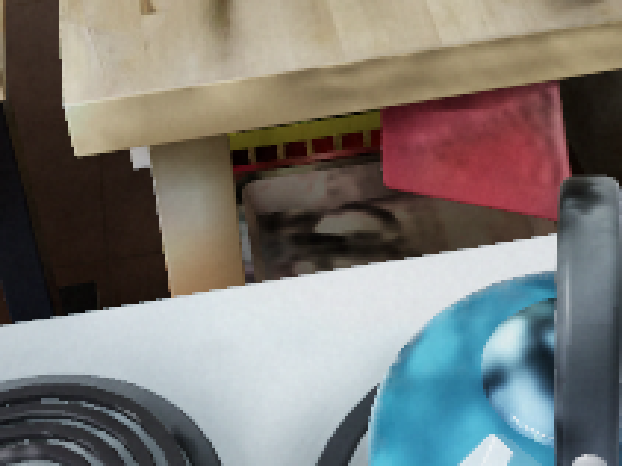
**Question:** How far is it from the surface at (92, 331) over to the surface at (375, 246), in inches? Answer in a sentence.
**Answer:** The segment joining the surface at (92, 331) and the surface at (375, 246) has a length of 28.4 inches.

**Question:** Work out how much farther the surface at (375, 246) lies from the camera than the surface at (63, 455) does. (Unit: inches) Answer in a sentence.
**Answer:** Compared with the surface at (63, 455), the surface at (375, 246) is farther from the lens by 30.2 inches.

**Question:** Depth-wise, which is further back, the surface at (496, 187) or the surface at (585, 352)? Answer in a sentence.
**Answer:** Comparing how far the surface at (496, 187) and the surface at (585, 352) are from the camera, the farther is the surface at (496, 187).

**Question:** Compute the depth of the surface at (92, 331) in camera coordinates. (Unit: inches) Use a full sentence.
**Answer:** The distance between the camera and the surface at (92, 331) comes out to 35.5 inches.

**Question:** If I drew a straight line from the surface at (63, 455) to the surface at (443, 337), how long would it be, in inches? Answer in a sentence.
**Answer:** The 3D distance between the surface at (63, 455) and the surface at (443, 337) comes to 8.6 inches.

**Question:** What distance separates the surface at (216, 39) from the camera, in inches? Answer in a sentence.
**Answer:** From where the picture was taken, the surface at (216, 39) is about 44.1 inches away.

